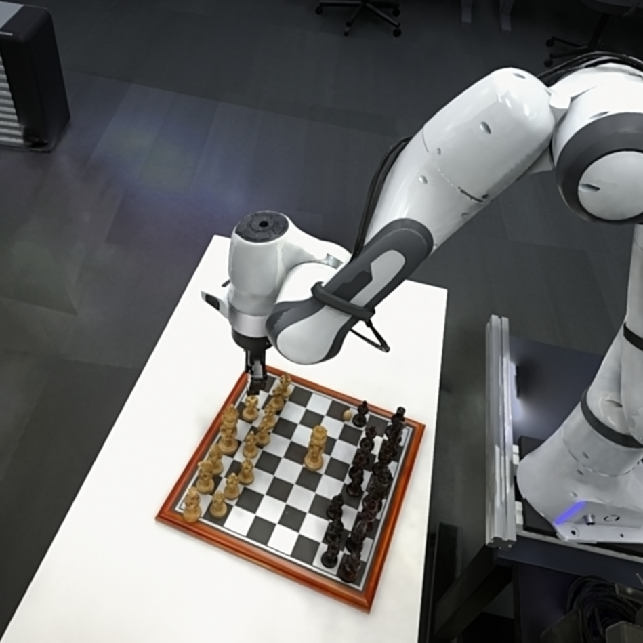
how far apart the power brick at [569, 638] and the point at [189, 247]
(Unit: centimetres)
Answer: 204.4 centimetres
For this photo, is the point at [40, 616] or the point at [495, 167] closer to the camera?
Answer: the point at [495, 167]
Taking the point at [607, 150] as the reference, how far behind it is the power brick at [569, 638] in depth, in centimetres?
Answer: 33.4 centimetres
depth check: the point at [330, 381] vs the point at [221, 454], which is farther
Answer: the point at [330, 381]
